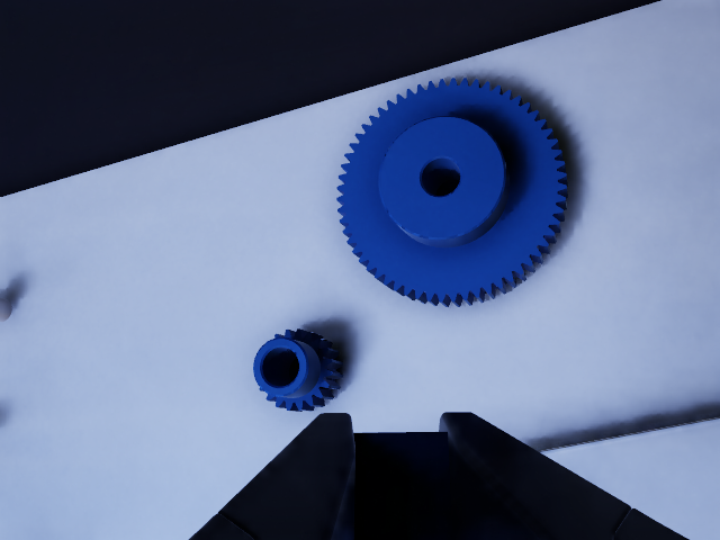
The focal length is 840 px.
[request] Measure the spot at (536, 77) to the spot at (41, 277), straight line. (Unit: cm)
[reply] 16.4
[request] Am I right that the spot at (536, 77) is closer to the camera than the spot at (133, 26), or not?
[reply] yes
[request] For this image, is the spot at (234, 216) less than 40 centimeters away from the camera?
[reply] yes
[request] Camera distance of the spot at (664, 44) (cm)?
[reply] 22.9
